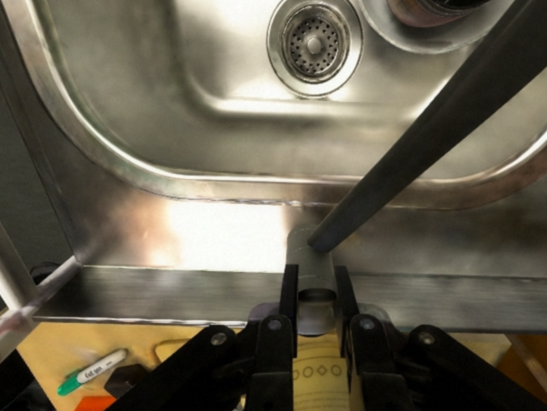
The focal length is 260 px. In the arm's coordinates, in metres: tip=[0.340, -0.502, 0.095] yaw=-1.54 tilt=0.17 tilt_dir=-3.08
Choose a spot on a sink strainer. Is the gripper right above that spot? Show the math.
Sink strainer: pixel (322, 52)
Where the gripper would land: (309, 186)
Error right in the picture ≈ 0.022 m
Error up in the picture ≈ 0.117 m
Picture right, in the arm's axes = (cos(yaw), sin(yaw)) = (cos(-1.54), sin(-1.54)) = (0.031, -1.000)
Picture up, in the arm's axes = (-sin(yaw), cos(yaw)) = (1.000, 0.031)
Move = error right × picture right + error up × picture up = 0.022 × (0.031, -1.000) + 0.117 × (1.000, 0.031) = (0.118, -0.018) m
Target = tip + move = (0.340, -0.502) + (0.118, -0.018) = (0.458, -0.520) m
Length of the move = √(0.118² + (-0.018)²) = 0.119 m
Lined up (within 0.02 m)? 0.119 ≥ 0.02, so no
